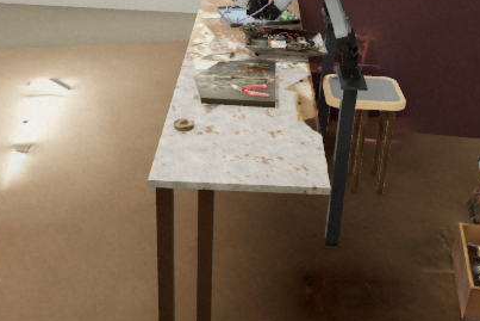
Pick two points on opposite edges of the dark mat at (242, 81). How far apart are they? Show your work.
Actual span: about 30.2 cm
Edges: (194, 78), (274, 83)
Span in pixels = sqrt((274 - 194)^2 + (83 - 78)^2) = 80 px
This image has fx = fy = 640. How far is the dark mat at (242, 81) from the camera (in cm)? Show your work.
Distance from the camera = focal length * actual span / span in pixels = 640 * 30.2 / 80 = 241.6 cm
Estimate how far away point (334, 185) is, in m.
2.703
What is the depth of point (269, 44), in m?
2.761
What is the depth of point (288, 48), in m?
2.718
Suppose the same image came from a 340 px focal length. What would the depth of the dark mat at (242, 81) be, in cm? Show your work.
Distance from the camera = focal length * actual span / span in pixels = 340 * 30.2 / 80 = 128.3 cm
